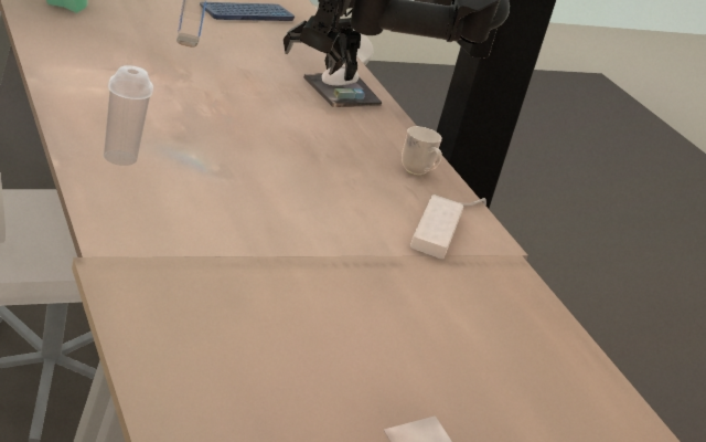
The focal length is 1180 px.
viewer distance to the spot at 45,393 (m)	2.90
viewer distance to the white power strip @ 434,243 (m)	2.53
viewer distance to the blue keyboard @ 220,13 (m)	3.50
